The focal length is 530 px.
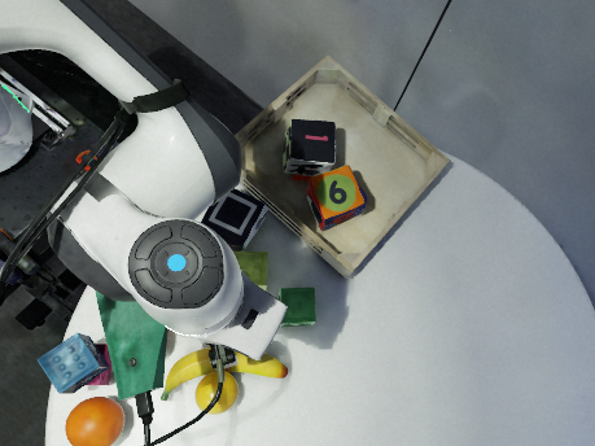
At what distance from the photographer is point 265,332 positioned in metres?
0.558

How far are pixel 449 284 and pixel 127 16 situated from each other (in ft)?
6.209

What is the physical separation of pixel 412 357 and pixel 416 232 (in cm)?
21.6

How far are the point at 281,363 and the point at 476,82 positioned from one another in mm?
808

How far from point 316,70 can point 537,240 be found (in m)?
0.517

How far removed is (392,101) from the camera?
4.980 ft

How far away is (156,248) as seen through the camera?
16.57 inches

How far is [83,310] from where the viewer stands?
858mm

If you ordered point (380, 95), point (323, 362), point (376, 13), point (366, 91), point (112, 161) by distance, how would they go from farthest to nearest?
point (380, 95) → point (376, 13) → point (366, 91) → point (323, 362) → point (112, 161)

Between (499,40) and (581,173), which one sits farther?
(581,173)

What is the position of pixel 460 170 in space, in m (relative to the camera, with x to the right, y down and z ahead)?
(0.312, -0.100, 0.975)

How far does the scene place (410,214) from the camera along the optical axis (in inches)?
37.05

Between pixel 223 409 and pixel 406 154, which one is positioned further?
pixel 406 154

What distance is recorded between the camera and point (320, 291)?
0.890 m

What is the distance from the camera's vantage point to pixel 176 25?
213.0 centimetres

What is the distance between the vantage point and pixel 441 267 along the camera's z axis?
916 mm

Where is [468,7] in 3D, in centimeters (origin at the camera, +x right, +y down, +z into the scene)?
(36.0, -45.5, 106.1)
